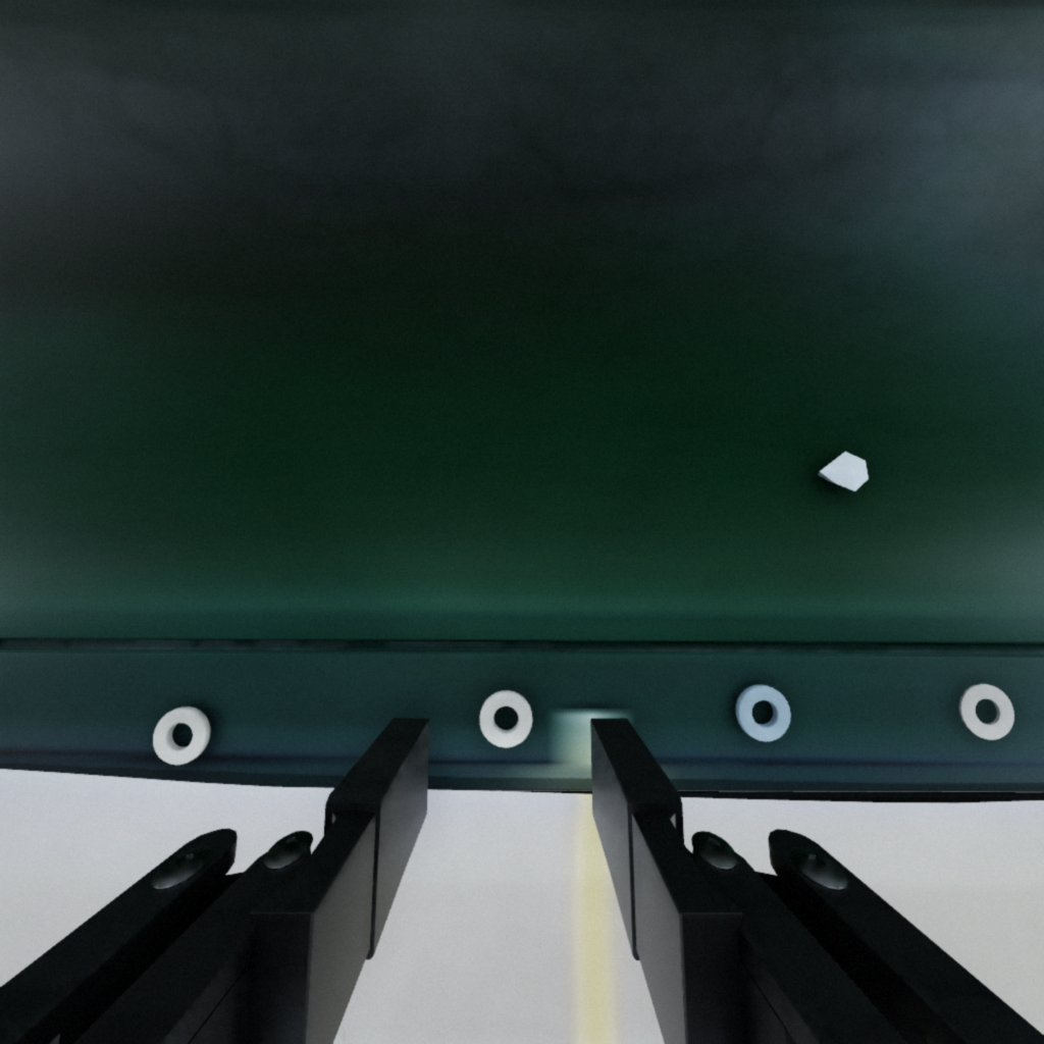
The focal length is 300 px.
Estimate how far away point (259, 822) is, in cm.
7.8
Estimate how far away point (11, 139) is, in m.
0.110
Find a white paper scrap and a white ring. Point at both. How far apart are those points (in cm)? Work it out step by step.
White paper scrap: at (856, 473), depth ≈ 9.3 cm
White ring: at (491, 735), depth ≈ 8.0 cm
Gap in the image plane ≈ 13.1 cm
Depth gap = 9.3 - 8.0 = 1.3 cm
Distance = sqrt(gap in the image plane^2 + depth gap^2) = sqrt(13.1^2 + 1.3^2) = 13.2 cm
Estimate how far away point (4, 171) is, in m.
0.108
